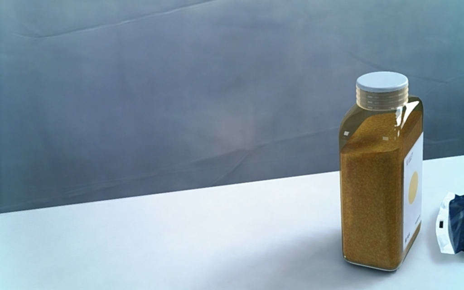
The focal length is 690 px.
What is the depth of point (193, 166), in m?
1.099
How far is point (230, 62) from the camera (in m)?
1.039
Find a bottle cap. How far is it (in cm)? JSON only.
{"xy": [387, 99], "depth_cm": 53.8}
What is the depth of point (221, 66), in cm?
104.0
